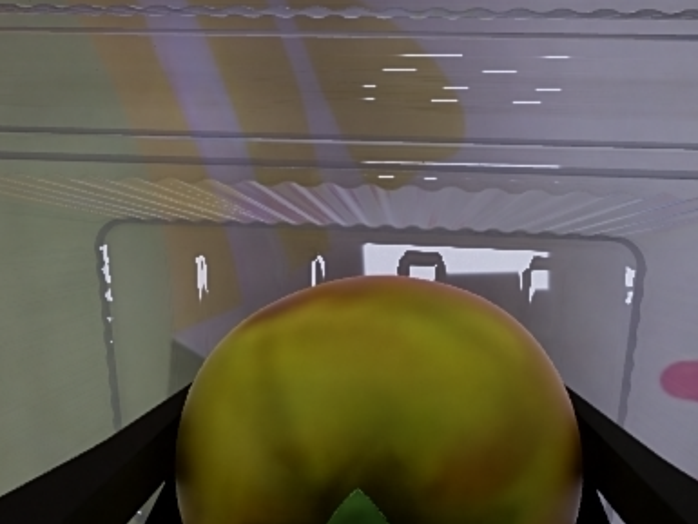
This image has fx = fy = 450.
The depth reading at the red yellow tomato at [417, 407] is 67 mm.
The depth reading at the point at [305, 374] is 72 mm.
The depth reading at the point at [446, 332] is 74 mm.
